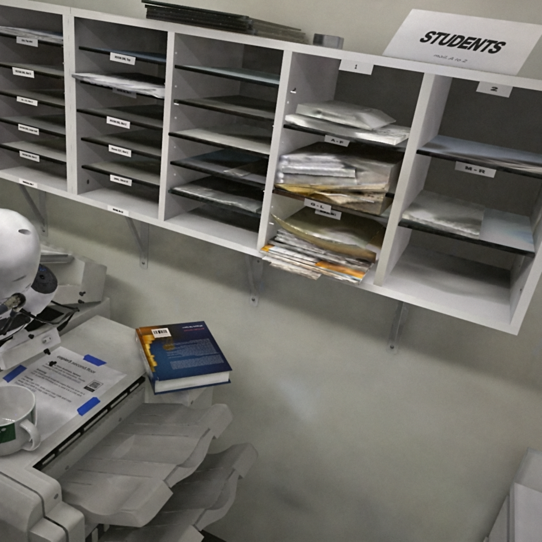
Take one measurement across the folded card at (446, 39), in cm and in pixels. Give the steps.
Physical span ≈ 21.1 cm
Edge pixels: (395, 33), (531, 50)
Span in the image = √((531 − 395)² + (50 − 33)²) = 137 px
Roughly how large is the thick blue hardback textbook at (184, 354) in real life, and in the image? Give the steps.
Physical span ≈ 19.9 cm
Edge pixels: (142, 361), (220, 349)
Span in the image = √((220 − 142)² + (361 − 349)²) = 79 px
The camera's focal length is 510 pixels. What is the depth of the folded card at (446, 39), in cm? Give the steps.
Distance = focal length × physical span ÷ span in the image = 510 × 21.1 ÷ 137 = 78.5 cm
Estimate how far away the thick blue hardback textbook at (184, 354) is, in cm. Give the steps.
Distance = focal length × physical span ÷ span in the image = 510 × 19.9 ÷ 79 = 128.5 cm
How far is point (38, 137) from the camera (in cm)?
138.9
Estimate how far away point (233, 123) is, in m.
1.287
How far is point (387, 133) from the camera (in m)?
0.955
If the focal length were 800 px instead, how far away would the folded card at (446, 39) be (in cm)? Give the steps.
Distance = focal length × physical span ÷ span in the image = 800 × 21.1 ÷ 137 = 123.2 cm
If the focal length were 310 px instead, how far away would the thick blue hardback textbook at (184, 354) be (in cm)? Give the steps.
Distance = focal length × physical span ÷ span in the image = 310 × 19.9 ÷ 79 = 78.1 cm
